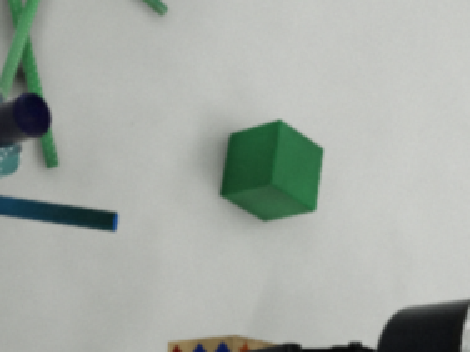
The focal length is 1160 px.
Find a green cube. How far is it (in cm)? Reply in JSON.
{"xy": [272, 176], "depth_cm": 78.7}
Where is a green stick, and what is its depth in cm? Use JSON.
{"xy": [5, 84], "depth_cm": 67.5}
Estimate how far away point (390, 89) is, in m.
1.00
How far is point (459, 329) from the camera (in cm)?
52.8
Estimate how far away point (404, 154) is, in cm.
99.8
